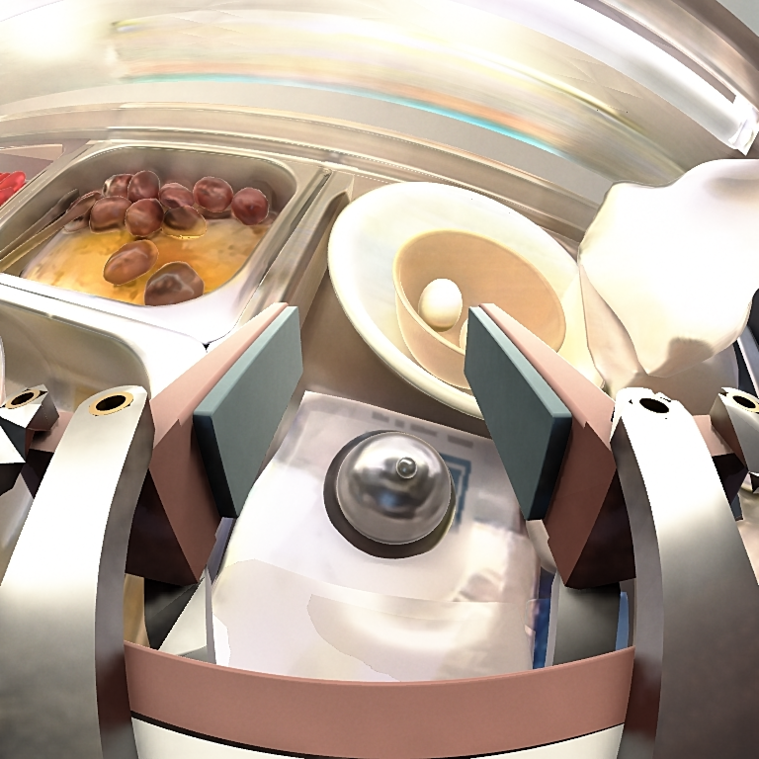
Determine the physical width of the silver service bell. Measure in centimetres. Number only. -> 8.3
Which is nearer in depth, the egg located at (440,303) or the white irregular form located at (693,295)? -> white irregular form
